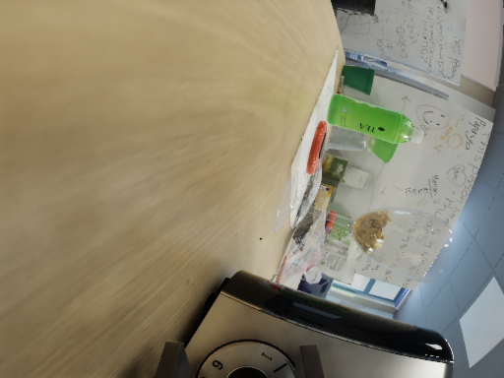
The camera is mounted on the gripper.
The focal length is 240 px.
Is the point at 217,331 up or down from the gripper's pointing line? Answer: down
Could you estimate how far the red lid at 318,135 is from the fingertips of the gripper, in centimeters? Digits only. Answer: 32.5
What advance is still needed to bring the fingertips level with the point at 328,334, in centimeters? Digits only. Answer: 2.1
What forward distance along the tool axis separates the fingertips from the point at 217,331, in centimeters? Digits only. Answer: 2.5
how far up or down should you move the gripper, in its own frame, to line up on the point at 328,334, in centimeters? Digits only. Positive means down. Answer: 1.5
